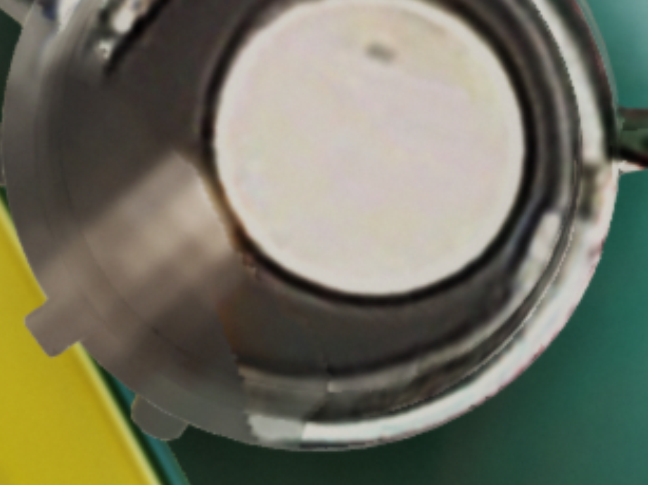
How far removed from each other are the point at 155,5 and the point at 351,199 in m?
0.022

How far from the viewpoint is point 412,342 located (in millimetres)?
146

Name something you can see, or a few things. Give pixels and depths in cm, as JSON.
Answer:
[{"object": "silver watch case", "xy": [351, 26], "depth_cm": 14.1}]

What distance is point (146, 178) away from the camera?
0.478 ft

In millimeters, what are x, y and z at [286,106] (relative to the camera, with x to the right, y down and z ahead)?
(-3, -11, 143)

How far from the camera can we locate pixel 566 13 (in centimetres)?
13.2

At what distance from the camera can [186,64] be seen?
143 millimetres

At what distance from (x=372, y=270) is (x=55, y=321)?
25 millimetres

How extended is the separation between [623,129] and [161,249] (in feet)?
0.128

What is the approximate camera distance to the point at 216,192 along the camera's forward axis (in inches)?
5.72

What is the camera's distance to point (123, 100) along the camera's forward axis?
14.4 cm

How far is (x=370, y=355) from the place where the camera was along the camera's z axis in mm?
147

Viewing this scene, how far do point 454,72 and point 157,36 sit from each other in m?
0.024

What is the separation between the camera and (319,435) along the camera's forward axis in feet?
0.464

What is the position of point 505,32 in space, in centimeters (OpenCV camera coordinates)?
(1.4, -1.7, 14.0)
